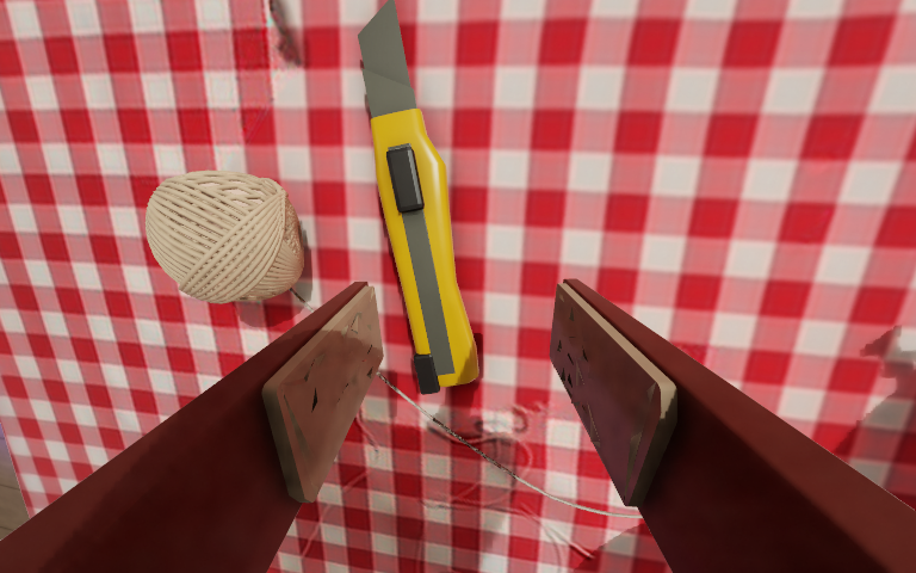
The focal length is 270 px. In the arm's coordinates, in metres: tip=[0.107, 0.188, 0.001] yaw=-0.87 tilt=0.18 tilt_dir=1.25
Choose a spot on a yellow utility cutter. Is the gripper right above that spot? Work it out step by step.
Yellow utility cutter: at (426, 270)
Going straight down, the gripper lands at: (476, 280)
Gap right in the picture ~ -0.023 m
Gap up in the picture ~ 0.007 m
Picture right, in the arm's axes = (cos(yaw), sin(yaw)) = (cos(-0.87), sin(-0.87)) = (0.645, -0.764)
Picture up, in the arm's axes = (-sin(yaw), cos(yaw)) = (0.764, 0.645)
Move = gap right * picture right + gap up * picture up = -0.023 * (0.645, -0.764) + 0.007 * (0.764, 0.645) = (-0.009, 0.022) m
Goal = tip + move = (0.107, 0.188) + (-0.009, 0.022) = (0.098, 0.210) m
Distance to move = sqrt((-0.009)**2 + 0.022**2) = 0.024 m
Lined up (within 0.02 m)? 0.024 >= 0.02, so no
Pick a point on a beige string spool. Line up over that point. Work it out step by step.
Beige string spool: at (257, 248)
Going straight down, the gripper lands at: (476, 280)
Gap right in the picture ~ -0.078 m
Gap up in the picture ~ 0.019 m
Picture right, in the arm's axes = (cos(yaw), sin(yaw)) = (cos(-0.87), sin(-0.87)) = (0.645, -0.764)
Picture up, in the arm's axes = (-sin(yaw), cos(yaw)) = (0.764, 0.645)
Move = gap right * picture right + gap up * picture up = -0.078 * (0.645, -0.764) + 0.019 * (0.764, 0.645) = (-0.036, 0.072) m
Goal = tip + move = (0.107, 0.188) + (-0.036, 0.072) = (0.071, 0.260) m
Distance to move = sqrt((-0.036)**2 + 0.072**2) = 0.080 m
Lined up already (within 0.02 m)? 0.080 >= 0.02, so no
